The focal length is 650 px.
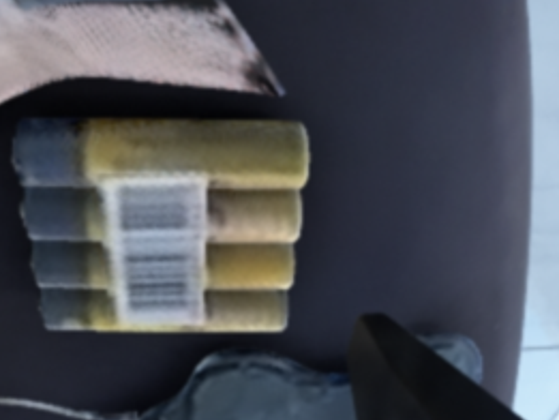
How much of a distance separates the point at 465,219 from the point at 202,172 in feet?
0.204

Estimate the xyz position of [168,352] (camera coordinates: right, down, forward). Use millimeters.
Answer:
(-22, 29, 129)

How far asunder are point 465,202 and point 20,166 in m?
0.084

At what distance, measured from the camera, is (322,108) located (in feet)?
0.332

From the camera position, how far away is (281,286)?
107mm

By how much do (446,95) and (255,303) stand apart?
4.8 cm

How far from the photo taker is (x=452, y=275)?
0.441 ft

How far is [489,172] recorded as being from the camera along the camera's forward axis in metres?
0.127

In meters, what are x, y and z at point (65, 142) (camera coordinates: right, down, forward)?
(-0.030, -0.009, 0.086)

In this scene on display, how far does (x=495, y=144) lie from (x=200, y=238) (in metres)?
0.064

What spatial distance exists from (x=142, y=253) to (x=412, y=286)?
0.192 feet

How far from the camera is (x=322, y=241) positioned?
0.384ft

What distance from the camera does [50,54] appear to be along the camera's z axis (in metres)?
0.079

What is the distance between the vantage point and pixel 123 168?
88 millimetres

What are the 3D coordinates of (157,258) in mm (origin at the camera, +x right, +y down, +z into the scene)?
(-19, 8, 98)

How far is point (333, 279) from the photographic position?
123 mm

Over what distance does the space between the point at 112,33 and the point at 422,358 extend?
2.17 inches

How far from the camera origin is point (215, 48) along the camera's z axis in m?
0.057
